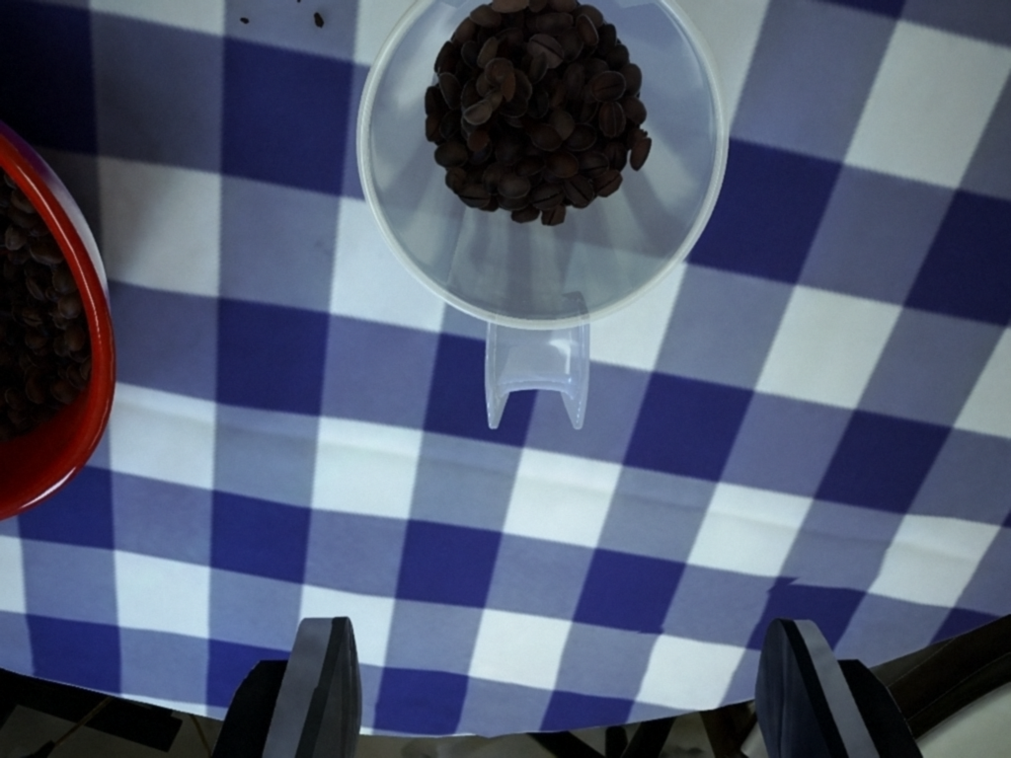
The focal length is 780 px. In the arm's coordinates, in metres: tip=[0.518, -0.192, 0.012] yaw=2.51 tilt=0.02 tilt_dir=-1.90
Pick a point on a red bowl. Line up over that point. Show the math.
Red bowl: at (41, 472)
Going straight down, the gripper lands at: (540, 364)
Error right in the picture ≈ -0.161 m
Error up in the picture ≈ -0.053 m
Picture right, in the arm's axes = (cos(yaw), sin(yaw)) = (cos(2.51), sin(2.51)) = (-0.807, 0.590)
Picture up, in the arm's axes = (-sin(yaw), cos(yaw)) = (-0.590, -0.807)
Move = error right × picture right + error up × picture up = -0.161 × (-0.807, 0.590) + (-0.053) × (-0.590, -0.807) = (0.161, -0.052) m
Target = tip + move = (0.518, -0.192) + (0.161, -0.052) = (0.679, -0.244) m
Distance to move = √(0.161² + (-0.052)²) = 0.169 m
Lined up before moving (within 0.02 m)? 0.169 ≥ 0.02, so no
